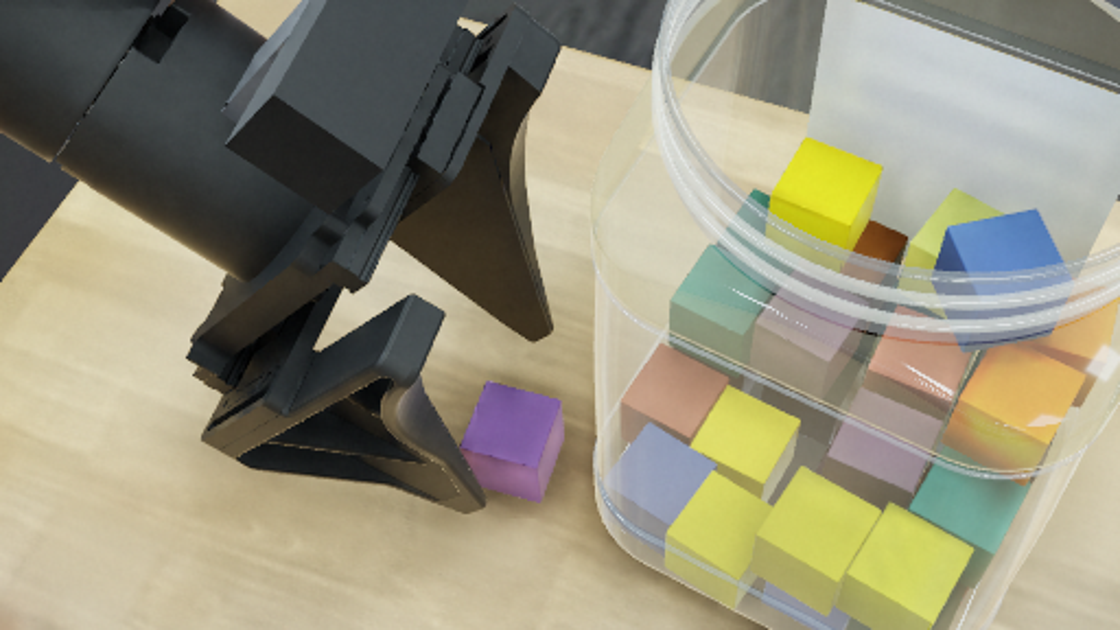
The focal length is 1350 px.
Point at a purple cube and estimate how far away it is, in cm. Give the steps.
Position in the image: (528, 438)
Opposite edges: (497, 492), (526, 391)
Span in the image = √((526 - 497)² + (492 - 391)²) = 105 px
Actual span ≈ 3.5 cm
Depth = focal length × actual span / span in the image = 1350 × 3.5 / 105 = 45.0 cm
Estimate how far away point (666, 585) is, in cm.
41.7
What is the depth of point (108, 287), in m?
0.488
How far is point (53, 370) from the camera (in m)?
0.470
